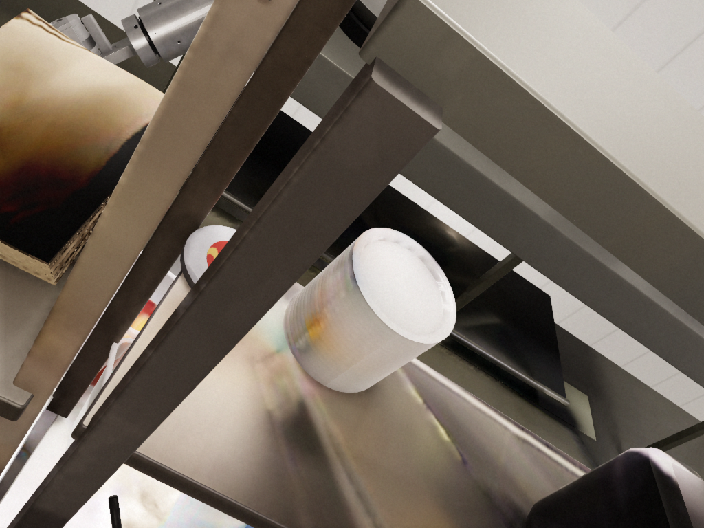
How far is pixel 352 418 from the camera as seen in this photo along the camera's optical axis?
0.649m

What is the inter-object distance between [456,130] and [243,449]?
39.0 cm

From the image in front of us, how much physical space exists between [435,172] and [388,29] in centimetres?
210.7

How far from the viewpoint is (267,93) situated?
0.551 m

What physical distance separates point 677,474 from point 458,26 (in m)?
0.547

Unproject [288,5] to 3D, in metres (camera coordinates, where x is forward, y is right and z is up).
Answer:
(0.247, -0.026, 0.105)

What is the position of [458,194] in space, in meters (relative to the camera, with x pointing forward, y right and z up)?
(2.366, 0.411, 0.270)

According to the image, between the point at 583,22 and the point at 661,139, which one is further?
the point at 583,22

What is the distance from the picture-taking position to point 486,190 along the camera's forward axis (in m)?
2.339

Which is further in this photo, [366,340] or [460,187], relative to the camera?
[460,187]

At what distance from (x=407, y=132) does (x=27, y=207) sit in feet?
1.174

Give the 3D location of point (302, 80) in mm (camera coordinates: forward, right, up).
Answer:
(2146, -173, 644)

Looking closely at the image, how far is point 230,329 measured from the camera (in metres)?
0.345

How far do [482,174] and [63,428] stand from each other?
1.743 m

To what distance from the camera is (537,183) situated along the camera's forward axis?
27.8cm

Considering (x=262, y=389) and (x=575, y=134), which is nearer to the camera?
(x=575, y=134)

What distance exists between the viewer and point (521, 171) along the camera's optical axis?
0.276 meters

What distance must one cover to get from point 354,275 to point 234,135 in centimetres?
17.7

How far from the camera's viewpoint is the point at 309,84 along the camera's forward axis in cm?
215.1

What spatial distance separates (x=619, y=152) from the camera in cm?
27.5

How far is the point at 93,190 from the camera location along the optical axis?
521 millimetres

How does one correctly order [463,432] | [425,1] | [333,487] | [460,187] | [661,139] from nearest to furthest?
[425,1] < [661,139] < [333,487] < [463,432] < [460,187]

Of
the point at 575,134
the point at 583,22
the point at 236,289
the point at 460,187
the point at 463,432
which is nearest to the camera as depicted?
the point at 575,134
